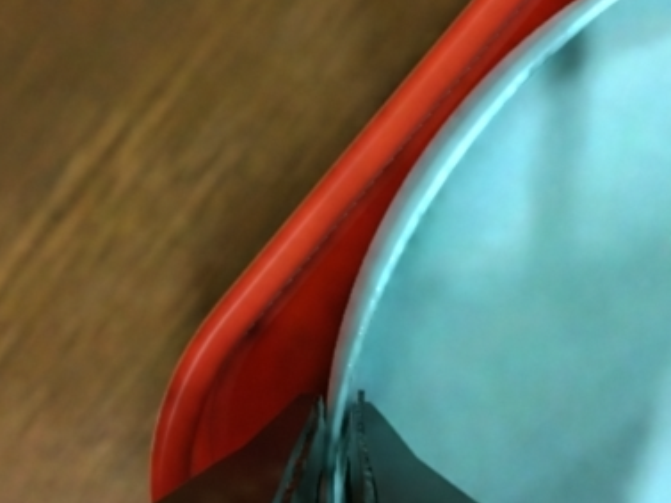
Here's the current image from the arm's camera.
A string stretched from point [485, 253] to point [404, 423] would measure 0.04 meters.
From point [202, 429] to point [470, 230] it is 0.06 meters.
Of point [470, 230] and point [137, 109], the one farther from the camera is point [470, 230].
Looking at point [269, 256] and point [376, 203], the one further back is point [376, 203].
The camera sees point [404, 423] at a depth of 0.17 meters.
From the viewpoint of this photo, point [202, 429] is 0.15 meters away.
